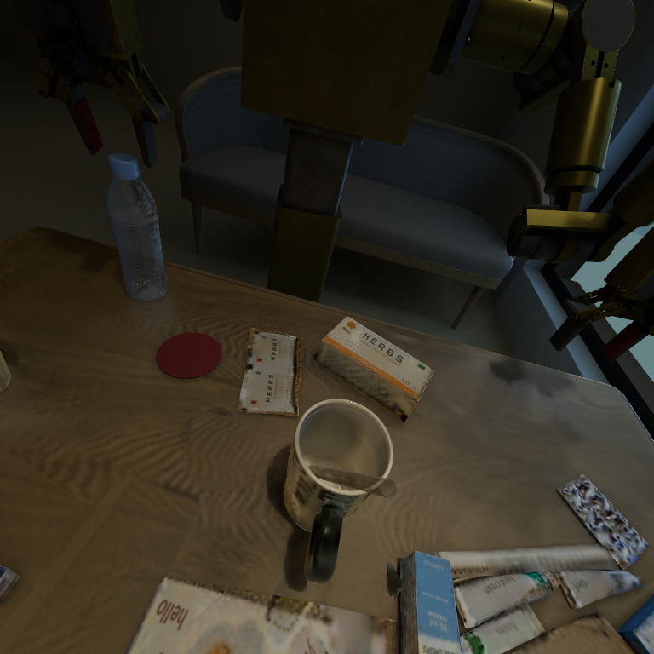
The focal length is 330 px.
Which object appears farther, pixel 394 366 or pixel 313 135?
pixel 313 135

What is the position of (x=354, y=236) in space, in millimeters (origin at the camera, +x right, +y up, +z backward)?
(131, 429, -1551)

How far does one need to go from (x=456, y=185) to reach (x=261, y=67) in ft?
5.525

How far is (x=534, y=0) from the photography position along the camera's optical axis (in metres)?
0.510

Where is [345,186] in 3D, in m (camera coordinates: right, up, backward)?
(0.100, 0.766, -1.782)

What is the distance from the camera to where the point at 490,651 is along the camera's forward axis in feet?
0.983

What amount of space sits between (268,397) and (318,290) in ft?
1.419

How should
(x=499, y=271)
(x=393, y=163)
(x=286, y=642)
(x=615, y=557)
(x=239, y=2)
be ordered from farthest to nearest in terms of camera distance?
(x=393, y=163), (x=499, y=271), (x=239, y=2), (x=615, y=557), (x=286, y=642)

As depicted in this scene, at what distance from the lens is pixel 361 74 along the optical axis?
0.532 m

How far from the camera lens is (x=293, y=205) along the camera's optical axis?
0.694 m

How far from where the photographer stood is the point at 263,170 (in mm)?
1686

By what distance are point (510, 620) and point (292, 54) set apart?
2.547 ft

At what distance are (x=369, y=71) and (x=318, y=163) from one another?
168 mm

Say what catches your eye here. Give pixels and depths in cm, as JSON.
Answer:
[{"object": "clear straw", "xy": [366, 485], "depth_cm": 24.6}, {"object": "clear water bottle", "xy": [132, 223], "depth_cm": 44.5}, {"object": "blister pack", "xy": [607, 518], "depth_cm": 43.2}, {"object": "long white strip", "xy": [467, 564], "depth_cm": 35.6}, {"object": "white rectangular packet", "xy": [273, 370], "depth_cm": 48.9}, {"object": "mug", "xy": [319, 436], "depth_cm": 36.2}]

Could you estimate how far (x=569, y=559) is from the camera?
15.06 inches

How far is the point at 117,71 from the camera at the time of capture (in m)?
0.332

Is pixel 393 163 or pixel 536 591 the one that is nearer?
pixel 536 591

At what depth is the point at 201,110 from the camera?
5.280 ft
